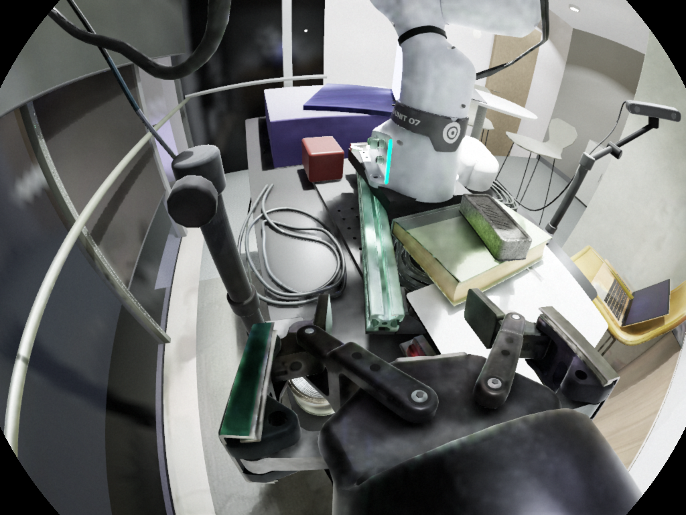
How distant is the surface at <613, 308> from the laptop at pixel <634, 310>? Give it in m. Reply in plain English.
distance from the laptop at pixel <634, 310> to the surface at <613, 308> is roughly 0.109 metres

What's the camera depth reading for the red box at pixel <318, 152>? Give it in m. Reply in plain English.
In this image, the depth of the red box at pixel <318, 152> is roughly 0.486 metres.

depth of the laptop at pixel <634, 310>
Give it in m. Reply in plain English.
The distance between the lens and the laptop at pixel <634, 310> is 0.524 metres.

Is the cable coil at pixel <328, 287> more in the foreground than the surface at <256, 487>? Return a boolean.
true

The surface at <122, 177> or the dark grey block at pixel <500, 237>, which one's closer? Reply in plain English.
In the depth comparison of the dark grey block at pixel <500, 237> and the surface at <122, 177>, the closer one is the dark grey block at pixel <500, 237>.

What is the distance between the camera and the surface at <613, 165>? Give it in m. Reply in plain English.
From where the picture was taken, the surface at <613, 165> is about 0.687 metres away.

